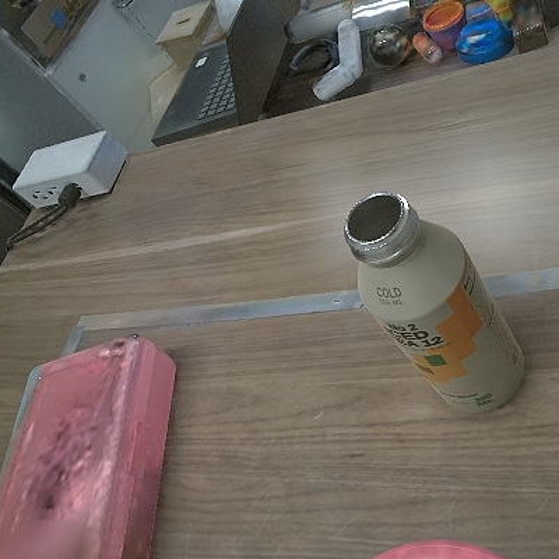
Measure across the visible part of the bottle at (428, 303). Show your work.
Physical span ~ 6.2 cm
Endpoints: (388, 334), (476, 268)
Span in the image = sqrt((476 - 388)**2 + (334 - 268)**2) = 110 px
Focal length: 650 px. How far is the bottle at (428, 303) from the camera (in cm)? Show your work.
Depth = focal length * physical span / span in the image = 650 * 6.2 / 110 = 36.6 cm
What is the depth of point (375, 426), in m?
0.477
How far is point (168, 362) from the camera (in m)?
0.590
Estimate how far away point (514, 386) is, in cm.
43.7
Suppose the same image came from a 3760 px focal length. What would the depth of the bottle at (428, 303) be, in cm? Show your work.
Depth = focal length * physical span / span in the image = 3760 * 6.2 / 110 = 211.9 cm
